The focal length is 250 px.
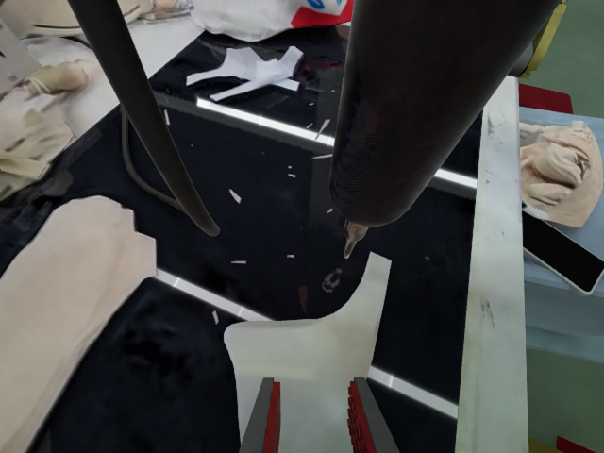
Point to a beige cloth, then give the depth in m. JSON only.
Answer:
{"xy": [553, 187], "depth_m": 0.369}

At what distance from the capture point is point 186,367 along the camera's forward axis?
6.63 inches

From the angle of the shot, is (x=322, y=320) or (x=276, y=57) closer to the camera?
(x=322, y=320)

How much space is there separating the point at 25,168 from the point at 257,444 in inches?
12.61

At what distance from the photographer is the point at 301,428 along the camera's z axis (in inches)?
5.98

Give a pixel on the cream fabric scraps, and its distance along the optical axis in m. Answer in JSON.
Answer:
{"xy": [24, 158], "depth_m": 0.240}

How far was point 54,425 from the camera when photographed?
0.502 ft

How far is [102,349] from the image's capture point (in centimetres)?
17.3

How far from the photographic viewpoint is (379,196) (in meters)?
0.090

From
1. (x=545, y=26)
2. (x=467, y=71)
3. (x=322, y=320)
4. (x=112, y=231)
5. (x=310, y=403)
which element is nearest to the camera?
(x=467, y=71)

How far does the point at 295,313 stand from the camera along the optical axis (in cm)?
18.6

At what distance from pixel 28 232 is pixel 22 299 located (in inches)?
2.92

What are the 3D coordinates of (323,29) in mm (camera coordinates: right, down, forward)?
(33, -308, 384)

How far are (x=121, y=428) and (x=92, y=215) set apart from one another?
0.162m

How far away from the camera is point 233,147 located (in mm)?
265

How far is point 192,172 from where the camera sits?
0.248m

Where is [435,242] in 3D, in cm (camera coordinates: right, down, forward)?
(11.7, 1.4, 21.6)

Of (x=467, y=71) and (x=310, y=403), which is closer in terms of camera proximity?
(x=467, y=71)

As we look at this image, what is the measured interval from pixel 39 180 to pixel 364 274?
31.9 cm

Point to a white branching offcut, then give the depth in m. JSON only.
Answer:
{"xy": [259, 77], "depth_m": 0.304}

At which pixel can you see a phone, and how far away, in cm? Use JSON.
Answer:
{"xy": [562, 252], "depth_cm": 34.7}
